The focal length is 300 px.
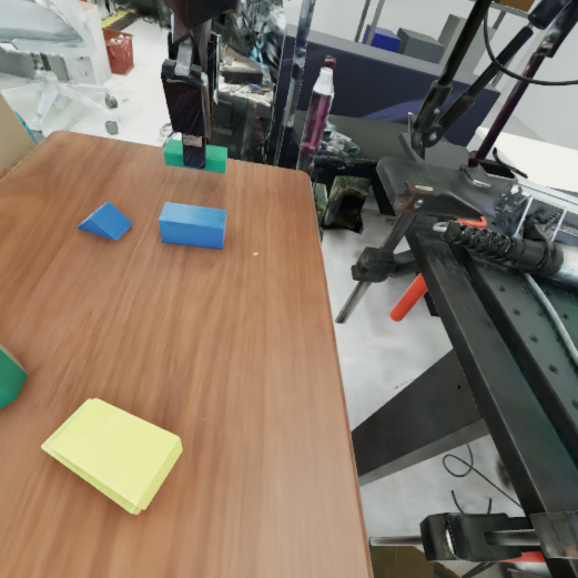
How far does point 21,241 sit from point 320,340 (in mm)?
279

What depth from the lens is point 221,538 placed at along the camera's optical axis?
0.17 m

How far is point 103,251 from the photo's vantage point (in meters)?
0.28

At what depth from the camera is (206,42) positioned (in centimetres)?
23.9

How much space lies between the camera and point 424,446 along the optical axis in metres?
0.41

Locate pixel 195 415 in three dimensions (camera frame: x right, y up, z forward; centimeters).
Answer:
(-6.4, -8.7, 21.0)

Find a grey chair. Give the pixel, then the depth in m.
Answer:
[18,17], 1.366 m

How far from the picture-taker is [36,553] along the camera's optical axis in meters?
0.16

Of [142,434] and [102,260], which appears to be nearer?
[142,434]

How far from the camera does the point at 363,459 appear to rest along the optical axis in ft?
1.86

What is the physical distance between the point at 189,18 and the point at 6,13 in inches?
78.32

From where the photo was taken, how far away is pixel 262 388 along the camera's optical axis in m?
0.23

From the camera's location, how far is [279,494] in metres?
0.19

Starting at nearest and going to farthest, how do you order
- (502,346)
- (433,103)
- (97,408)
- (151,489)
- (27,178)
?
1. (151,489)
2. (97,408)
3. (502,346)
4. (27,178)
5. (433,103)

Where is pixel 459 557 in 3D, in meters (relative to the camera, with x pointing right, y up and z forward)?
(0.105, -0.165, 0.189)

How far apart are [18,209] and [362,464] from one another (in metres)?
0.63

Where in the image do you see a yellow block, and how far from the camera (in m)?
(107, 440), 0.154 m

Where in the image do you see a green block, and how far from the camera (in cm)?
(219, 156), 31.0 cm

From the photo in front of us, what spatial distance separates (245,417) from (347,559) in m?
0.10

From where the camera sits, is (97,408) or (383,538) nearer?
(97,408)
